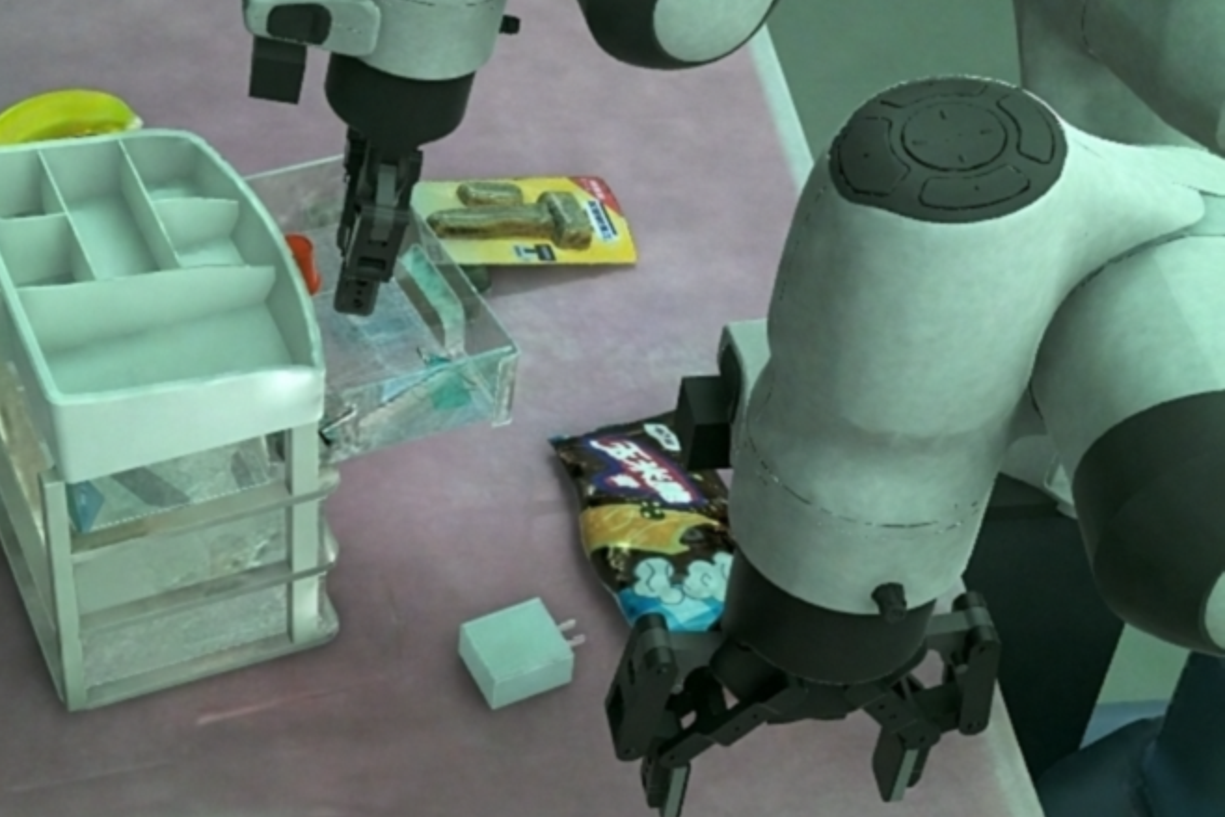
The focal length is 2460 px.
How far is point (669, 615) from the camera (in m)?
1.415
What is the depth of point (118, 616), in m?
1.337
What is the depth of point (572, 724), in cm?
139.1
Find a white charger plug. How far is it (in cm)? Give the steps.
Pixel: (505, 665)
Endpoints: (469, 669), (562, 636)
Size in the image = √((562 - 469)² + (669 - 636)²) = 99 px
Physical size ≈ 5.7 cm
Distance from the camera = focal length × physical size / size in the image = 2460 × 5.7 / 99 = 141.6 cm
